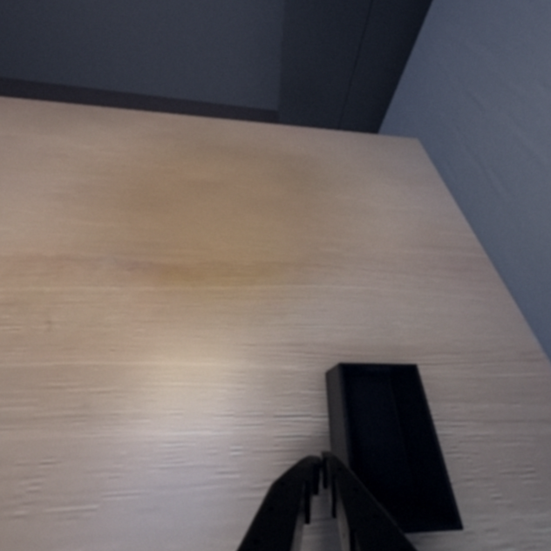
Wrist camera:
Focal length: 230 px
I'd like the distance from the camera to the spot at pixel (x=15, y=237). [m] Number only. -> 0.219
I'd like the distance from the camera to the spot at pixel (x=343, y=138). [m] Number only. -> 0.338
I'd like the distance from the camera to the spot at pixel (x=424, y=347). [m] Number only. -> 0.179
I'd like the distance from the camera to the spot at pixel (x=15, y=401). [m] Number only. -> 0.158
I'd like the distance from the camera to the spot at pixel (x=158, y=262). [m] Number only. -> 0.211
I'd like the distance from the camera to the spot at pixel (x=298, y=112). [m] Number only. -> 1.520
